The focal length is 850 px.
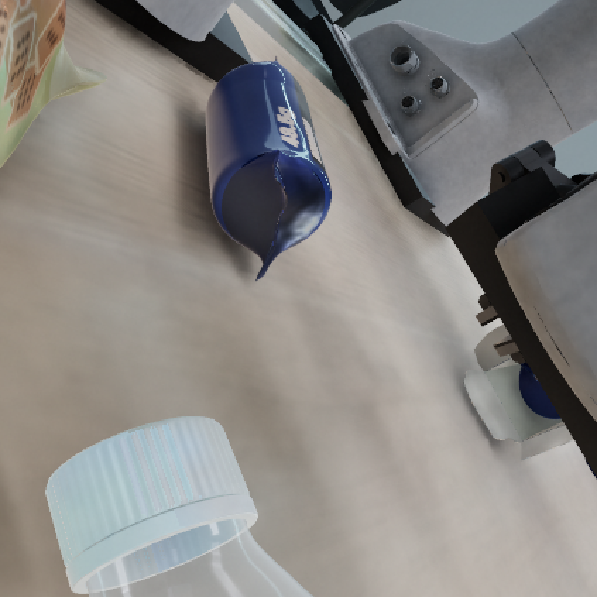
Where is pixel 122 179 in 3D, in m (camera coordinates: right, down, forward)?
(-0.056, -0.038, 0.268)

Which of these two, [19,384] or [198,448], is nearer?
[198,448]

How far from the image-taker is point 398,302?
52.5 cm

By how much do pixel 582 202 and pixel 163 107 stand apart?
179mm

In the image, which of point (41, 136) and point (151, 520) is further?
point (41, 136)

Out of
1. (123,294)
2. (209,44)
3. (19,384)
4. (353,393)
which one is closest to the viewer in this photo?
(19,384)

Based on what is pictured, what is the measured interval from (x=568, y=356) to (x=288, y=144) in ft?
0.430

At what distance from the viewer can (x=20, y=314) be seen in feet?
0.612

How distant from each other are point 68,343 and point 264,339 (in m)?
0.114

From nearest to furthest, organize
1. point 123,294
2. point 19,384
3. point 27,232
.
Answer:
point 19,384
point 27,232
point 123,294

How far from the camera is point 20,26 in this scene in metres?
0.186

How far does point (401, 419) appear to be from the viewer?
1.307 ft

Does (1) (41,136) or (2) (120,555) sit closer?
(2) (120,555)

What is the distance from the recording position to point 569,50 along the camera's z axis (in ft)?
2.356

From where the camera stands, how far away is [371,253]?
20.93 inches

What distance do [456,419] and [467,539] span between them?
0.113 meters

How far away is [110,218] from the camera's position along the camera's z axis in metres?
0.247

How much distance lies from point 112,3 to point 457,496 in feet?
0.896

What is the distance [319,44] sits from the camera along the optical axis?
2.539ft

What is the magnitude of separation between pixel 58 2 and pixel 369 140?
0.563 meters

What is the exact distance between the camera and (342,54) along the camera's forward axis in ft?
2.507

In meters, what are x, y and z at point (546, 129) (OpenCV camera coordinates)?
(0.219, -0.150, 0.747)

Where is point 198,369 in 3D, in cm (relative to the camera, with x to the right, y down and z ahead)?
(-2.9, 2.0, 24.6)
